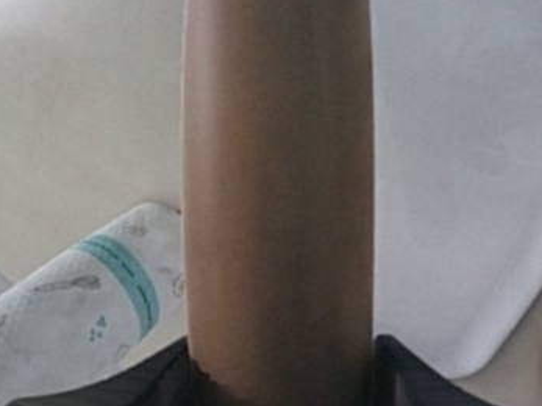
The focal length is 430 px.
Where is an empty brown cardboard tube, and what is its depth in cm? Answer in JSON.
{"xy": [311, 309], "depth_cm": 9.0}
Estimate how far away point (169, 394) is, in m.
0.091
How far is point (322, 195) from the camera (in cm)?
8.9
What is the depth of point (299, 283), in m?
0.089
